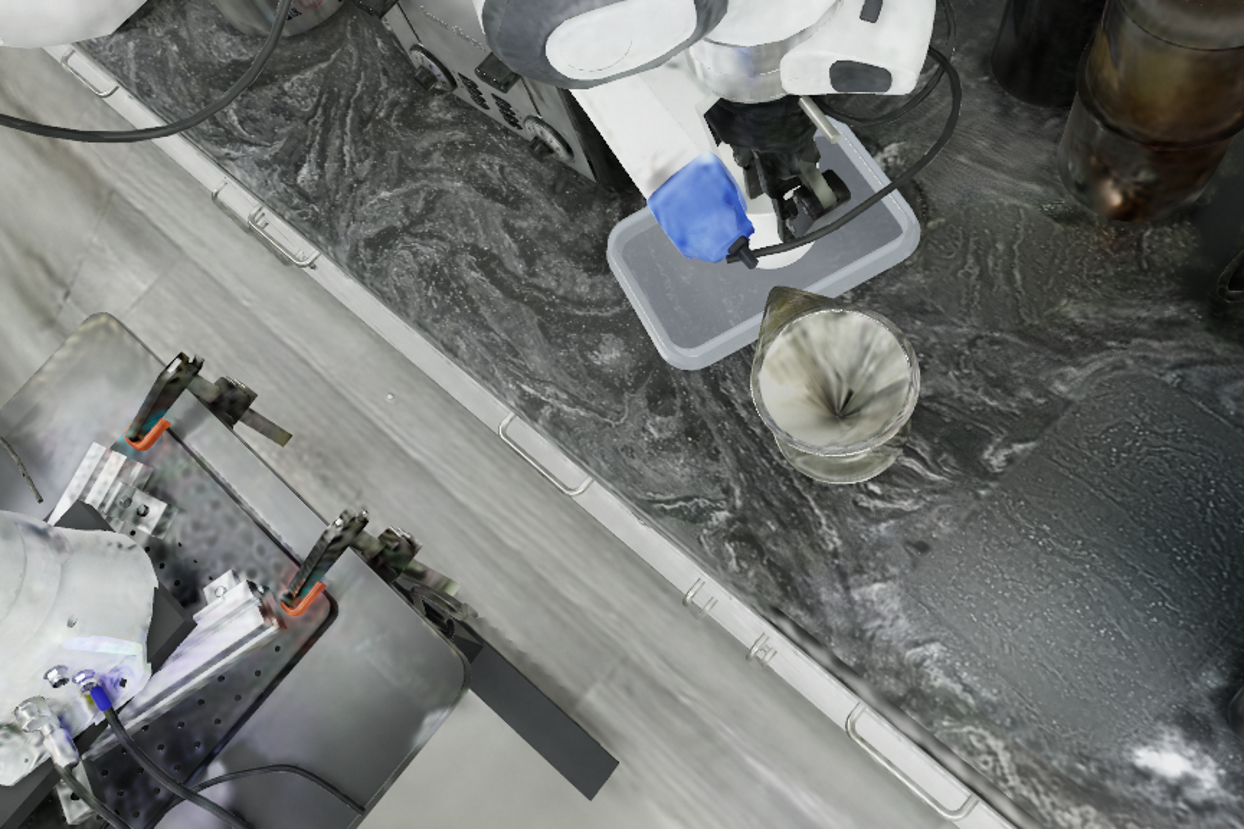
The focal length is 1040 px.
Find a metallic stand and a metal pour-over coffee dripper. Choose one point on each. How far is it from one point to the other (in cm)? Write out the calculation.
Metallic stand: pixel (861, 462), depth ≈ 75.3 cm
Metal pour-over coffee dripper: pixel (819, 383), depth ≈ 74.9 cm
Gap in the image plane ≈ 6.5 cm
Depth gap = 75.3 − 74.9 = 0.4 cm
Distance = √(gap in the image plane² + depth gap²) = √(6.5² + 0.4²) = 6.5 cm
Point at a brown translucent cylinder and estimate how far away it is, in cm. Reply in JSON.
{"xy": [1158, 141], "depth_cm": 67.1}
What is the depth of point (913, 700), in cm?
69.2
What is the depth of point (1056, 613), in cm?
68.9
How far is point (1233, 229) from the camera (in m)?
0.747
